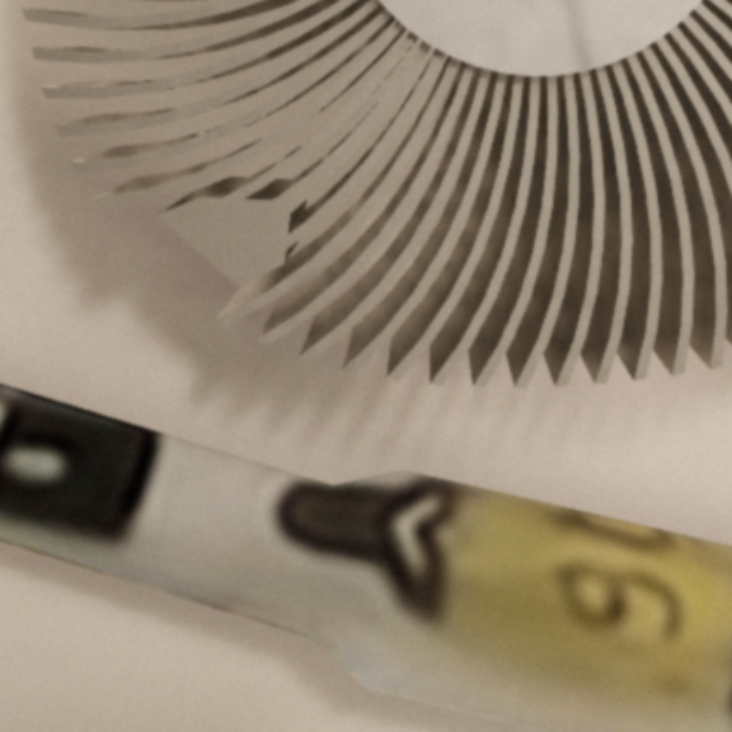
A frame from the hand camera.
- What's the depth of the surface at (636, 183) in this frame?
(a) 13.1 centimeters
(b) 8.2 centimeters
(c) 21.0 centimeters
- (a) 13.1 centimeters
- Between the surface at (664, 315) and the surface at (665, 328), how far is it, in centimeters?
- 0.2 centimeters
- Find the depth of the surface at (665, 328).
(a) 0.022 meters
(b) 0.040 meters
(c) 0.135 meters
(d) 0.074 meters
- (c) 0.135 meters
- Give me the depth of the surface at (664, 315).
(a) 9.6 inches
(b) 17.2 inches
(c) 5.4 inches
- (c) 5.4 inches
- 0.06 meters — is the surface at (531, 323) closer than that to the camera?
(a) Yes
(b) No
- (b) No
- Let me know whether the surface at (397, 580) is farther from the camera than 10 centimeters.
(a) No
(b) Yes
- (b) Yes
